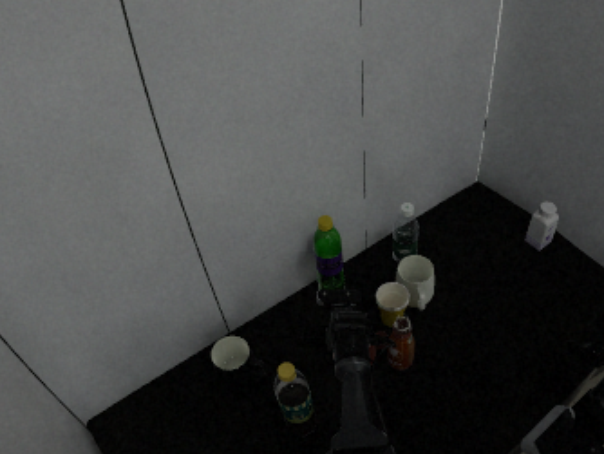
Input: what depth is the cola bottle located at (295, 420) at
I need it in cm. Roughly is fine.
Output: Roughly 102 cm
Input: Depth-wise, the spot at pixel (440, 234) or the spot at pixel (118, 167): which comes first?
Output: The spot at pixel (118, 167)
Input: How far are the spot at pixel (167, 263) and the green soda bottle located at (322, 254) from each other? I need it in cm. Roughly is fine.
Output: Roughly 33 cm
